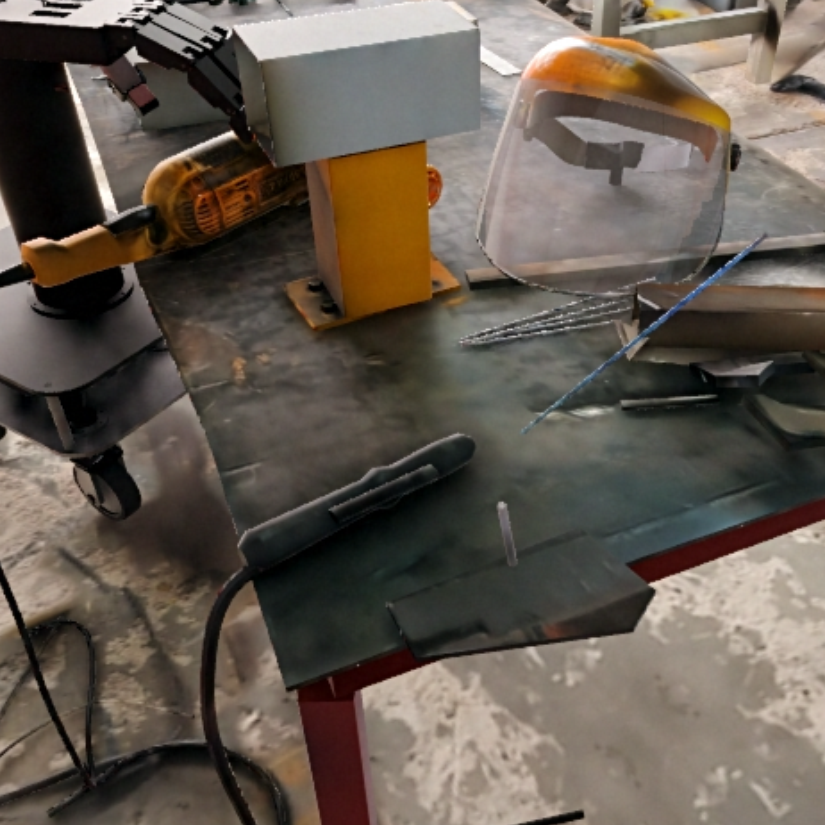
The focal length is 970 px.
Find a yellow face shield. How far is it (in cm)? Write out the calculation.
Location: (634, 141)
Endpoints: (581, 296), (643, 44)
Size in pixels = sqrt((643 - 581)**2 + (296 - 44)**2) = 260 px
Real size ~ 28.0 cm
Distance = focal length * real size / size in pixels = 970 * 28.0 / 260 = 104.5 cm
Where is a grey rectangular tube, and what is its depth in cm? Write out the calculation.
Location: (383, 102)
Endpoints: (243, 98), (480, 66)
Size in pixels = sqrt((480 - 243)**2 + (98 - 66)**2) = 239 px
Real size ~ 23.1 cm
Distance = focal length * real size / size in pixels = 970 * 23.1 / 239 = 93.8 cm
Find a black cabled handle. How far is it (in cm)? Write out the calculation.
Location: (395, 484)
Endpoints: (241, 558), (474, 441)
Size in pixels = sqrt((474 - 241)**2 + (558 - 441)**2) = 261 px
Real size ~ 22.4 cm
Distance = focal length * real size / size in pixels = 970 * 22.4 / 261 = 83.2 cm
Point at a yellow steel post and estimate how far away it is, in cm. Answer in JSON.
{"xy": [399, 263], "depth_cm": 101.8}
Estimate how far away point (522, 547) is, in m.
0.80
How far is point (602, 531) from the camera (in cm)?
81.6
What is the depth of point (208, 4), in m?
1.82
